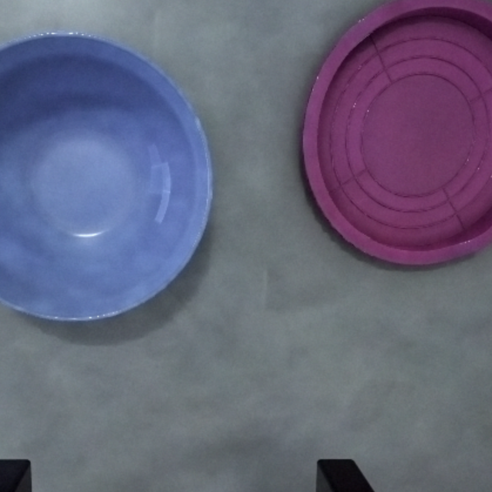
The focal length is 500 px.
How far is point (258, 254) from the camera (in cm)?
35.6
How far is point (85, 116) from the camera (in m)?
0.318
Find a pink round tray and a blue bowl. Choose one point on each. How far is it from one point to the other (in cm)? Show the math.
Pink round tray: at (457, 148), depth ≈ 35.3 cm
Blue bowl: at (74, 224), depth ≈ 33.4 cm
Offset in the image plane ≈ 27.3 cm
Depth offset = 35.3 - 33.4 = 1.9 cm
Total distance = √(offset in the image plane² + depth offset²) = √(27.3² + 1.9²) = 27.4 cm
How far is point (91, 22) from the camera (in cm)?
31.6
